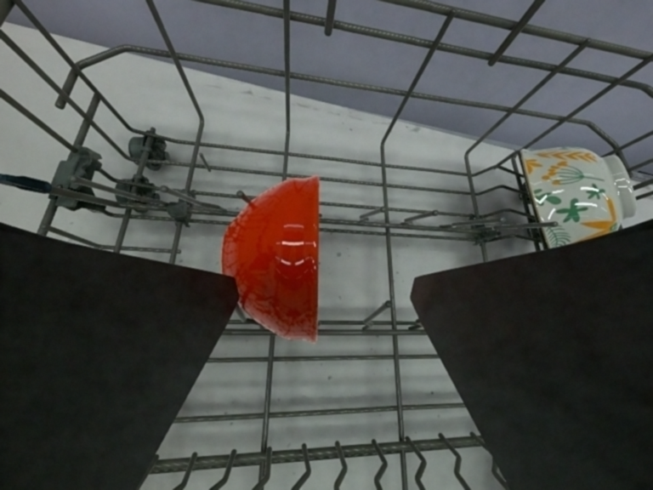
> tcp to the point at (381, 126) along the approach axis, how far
About 284 millimetres.
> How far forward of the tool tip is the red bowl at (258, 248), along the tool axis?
About 23 millimetres.
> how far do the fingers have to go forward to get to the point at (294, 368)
About 59 millimetres.
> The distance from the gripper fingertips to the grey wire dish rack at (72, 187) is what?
About 192 millimetres.
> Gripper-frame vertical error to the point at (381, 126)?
51 millimetres up.
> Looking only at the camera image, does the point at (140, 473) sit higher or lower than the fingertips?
Lower.
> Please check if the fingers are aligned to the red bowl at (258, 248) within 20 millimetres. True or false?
False.
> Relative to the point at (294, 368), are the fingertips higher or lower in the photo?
Higher.
